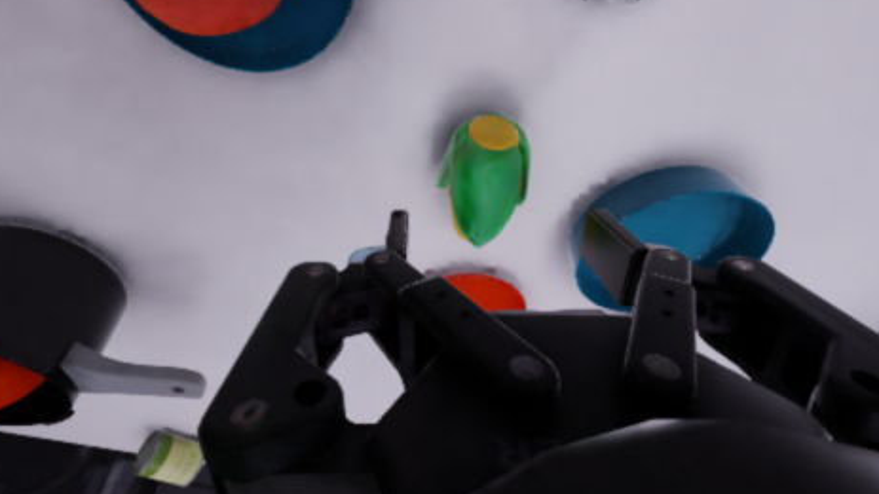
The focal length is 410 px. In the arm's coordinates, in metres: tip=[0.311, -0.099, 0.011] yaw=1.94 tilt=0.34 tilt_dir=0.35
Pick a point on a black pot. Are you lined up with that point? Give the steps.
Black pot: pixel (40, 318)
Where the gripper would land: (486, 188)
Error right in the picture ≈ -0.245 m
Error up in the picture ≈ -0.078 m
Picture right, in the arm's axes = (cos(yaw), sin(yaw)) = (cos(1.94), sin(1.94)) = (-0.361, 0.933)
Picture up, in the arm's axes = (-sin(yaw), cos(yaw)) = (-0.933, -0.361)
Move = error right · picture right + error up · picture up = -0.245 · (-0.361, 0.933) + (-0.078) · (-0.933, -0.361) = (0.161, -0.200) m
Goal = tip + move = (0.311, -0.099) + (0.161, -0.200) = (0.472, -0.299) m
Length of the move = √(0.161² + (-0.200)²) = 0.257 m
Lined up (within 0.02 m)? 0.257 ≥ 0.02, so no
